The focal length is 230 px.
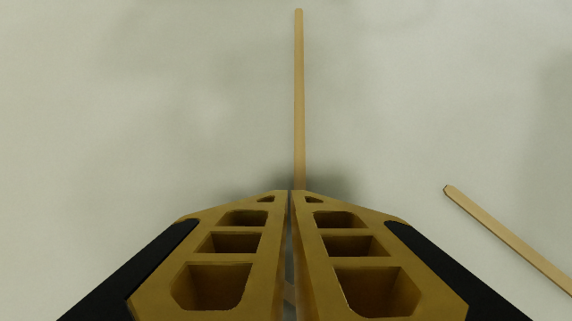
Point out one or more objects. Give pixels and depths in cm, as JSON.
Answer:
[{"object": "wooden stick", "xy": [298, 102], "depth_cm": 12.4}]

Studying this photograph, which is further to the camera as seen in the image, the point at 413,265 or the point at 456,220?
the point at 456,220

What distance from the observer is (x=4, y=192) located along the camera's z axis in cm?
11.0

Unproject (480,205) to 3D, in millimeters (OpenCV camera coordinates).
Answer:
(86, 20, 104)

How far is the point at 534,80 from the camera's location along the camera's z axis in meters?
0.129

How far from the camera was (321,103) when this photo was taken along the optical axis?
0.125 meters

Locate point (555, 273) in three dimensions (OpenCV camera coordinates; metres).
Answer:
(0.106, 0.044, 0.092)

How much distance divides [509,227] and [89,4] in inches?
10.71

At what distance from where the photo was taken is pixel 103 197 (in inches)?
4.25

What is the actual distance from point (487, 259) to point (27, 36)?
27.9 centimetres

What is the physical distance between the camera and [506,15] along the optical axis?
0.486 ft

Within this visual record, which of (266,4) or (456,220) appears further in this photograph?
(266,4)

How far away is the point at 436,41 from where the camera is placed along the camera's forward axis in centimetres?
14.1

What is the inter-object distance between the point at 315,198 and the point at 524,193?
104 millimetres

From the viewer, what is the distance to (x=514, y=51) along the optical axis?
5.39 inches

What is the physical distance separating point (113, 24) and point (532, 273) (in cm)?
25.5

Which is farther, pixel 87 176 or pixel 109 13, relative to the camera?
pixel 109 13

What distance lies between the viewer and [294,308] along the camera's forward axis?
0.296ft
